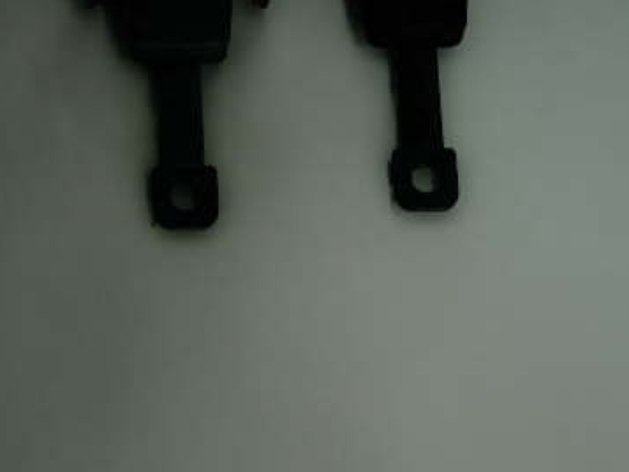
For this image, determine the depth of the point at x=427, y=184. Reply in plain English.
Its depth is about 1.61 meters.

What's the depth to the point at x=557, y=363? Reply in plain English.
The point at x=557, y=363 sits about 1.58 meters away.

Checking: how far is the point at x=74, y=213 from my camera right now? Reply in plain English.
It's 1.59 meters away.

